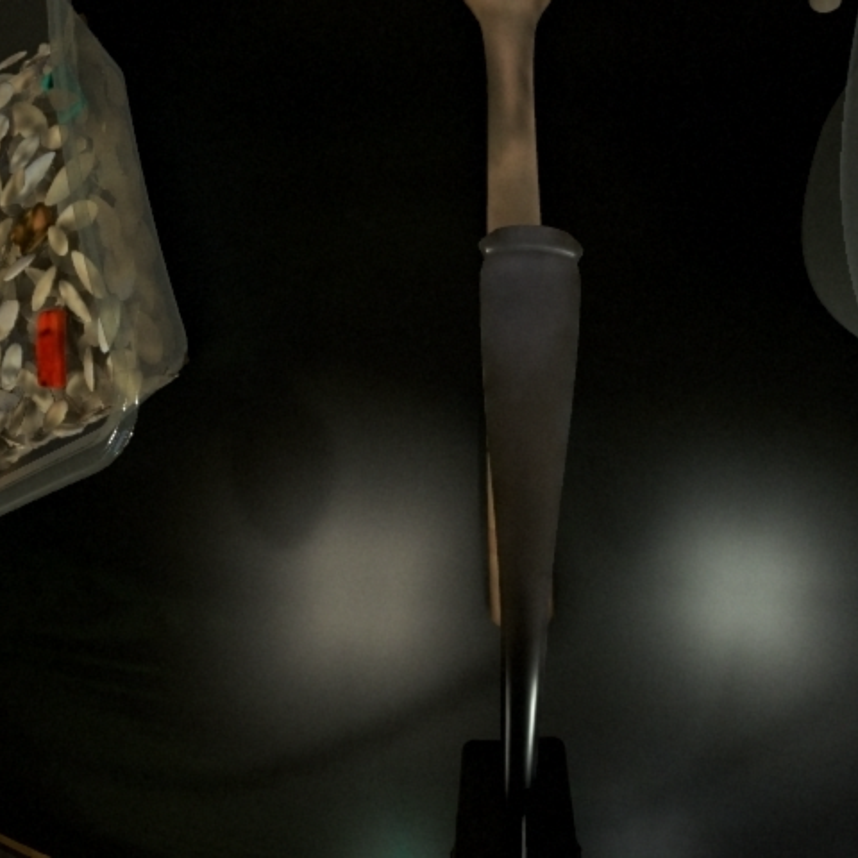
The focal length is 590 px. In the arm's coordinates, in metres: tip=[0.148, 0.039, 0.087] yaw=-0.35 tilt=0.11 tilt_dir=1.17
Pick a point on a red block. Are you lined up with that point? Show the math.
Red block: at (52, 344)
Where the gripper would land: (507, 539)
Error right in the image ≈ -0.145 m
Error up in the image ≈ 0.074 m
Image right, in the arm's axes = (cos(yaw), sin(yaw)) = (cos(-0.35), sin(-0.35)) = (0.939, -0.343)
Image up, in the arm's axes = (-sin(yaw), cos(yaw)) = (0.343, 0.939)
Move = error right × image right + error up × image up = -0.145 × (0.939, -0.343) + 0.074 × (0.343, 0.939) = (-0.111, 0.119) m
Target = tip + move = (0.148, 0.039) + (-0.111, 0.119) = (0.037, 0.158) m
Distance to move = √((-0.111)² + 0.119²) = 0.163 m
Lined up (within 0.02 m)? 0.163 ≥ 0.02, so no
